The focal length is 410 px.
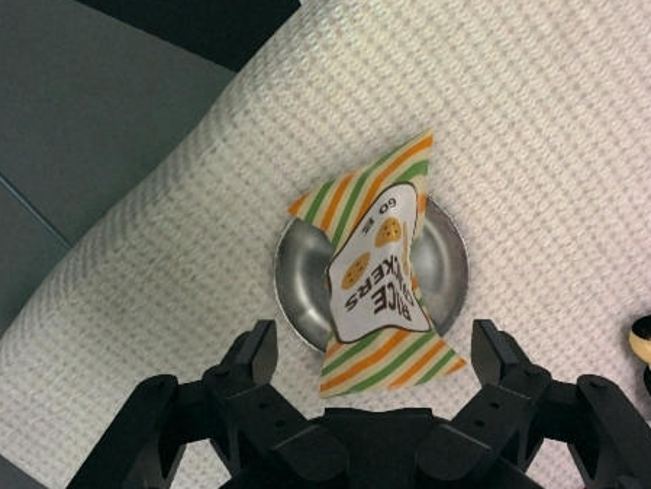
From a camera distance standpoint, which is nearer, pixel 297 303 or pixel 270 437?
pixel 270 437

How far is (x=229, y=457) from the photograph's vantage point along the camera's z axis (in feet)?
0.415

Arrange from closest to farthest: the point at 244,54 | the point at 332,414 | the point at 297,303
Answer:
the point at 332,414 → the point at 297,303 → the point at 244,54

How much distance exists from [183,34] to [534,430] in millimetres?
468

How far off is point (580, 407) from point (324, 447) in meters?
0.082

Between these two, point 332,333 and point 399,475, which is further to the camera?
point 332,333

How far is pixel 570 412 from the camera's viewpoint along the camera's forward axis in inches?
4.64

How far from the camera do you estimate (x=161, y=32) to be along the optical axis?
407 millimetres

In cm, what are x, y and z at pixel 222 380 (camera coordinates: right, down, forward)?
(-3.1, 4.3, 13.2)

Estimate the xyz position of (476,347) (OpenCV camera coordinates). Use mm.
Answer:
(64, 43, 165)

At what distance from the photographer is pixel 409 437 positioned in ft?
0.340

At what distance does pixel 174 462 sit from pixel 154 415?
0.068ft

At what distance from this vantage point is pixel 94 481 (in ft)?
0.319

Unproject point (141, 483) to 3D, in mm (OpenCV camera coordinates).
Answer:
(-40, 53, 95)

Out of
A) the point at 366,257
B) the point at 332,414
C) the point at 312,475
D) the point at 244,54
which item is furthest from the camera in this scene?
the point at 244,54

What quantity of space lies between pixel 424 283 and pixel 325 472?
0.733ft

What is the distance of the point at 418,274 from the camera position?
0.293 metres

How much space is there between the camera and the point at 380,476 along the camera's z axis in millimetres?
93

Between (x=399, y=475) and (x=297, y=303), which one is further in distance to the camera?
(x=297, y=303)

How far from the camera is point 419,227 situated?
0.256 meters

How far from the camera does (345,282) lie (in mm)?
250

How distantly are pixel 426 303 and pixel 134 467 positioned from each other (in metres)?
0.232

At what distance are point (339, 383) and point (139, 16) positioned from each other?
34.4 cm
